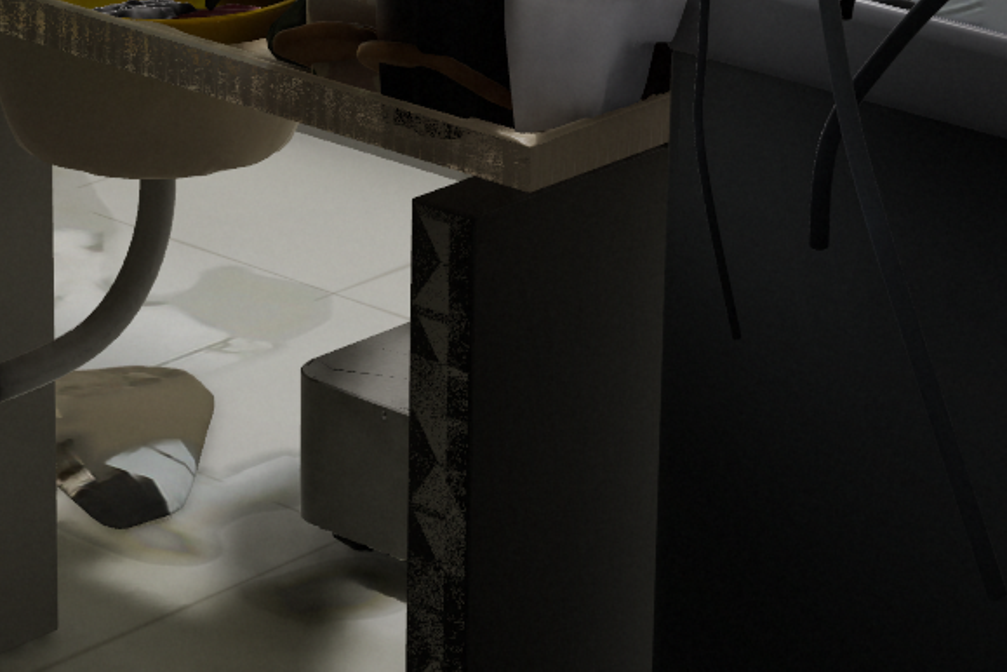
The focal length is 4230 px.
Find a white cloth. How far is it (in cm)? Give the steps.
Location: (576, 25)
Endpoints: (506, 40), (678, 23)
Apparent size = sqrt((678 - 506)^2 + (40 - 23)^2) = 173 px
True size ≈ 16.4 cm
Distance = focal length * true size / apparent size = 4230 * 16.4 / 173 = 401.0 cm
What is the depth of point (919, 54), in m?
3.731
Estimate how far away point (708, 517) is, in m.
4.018
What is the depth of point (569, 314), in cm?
405.7
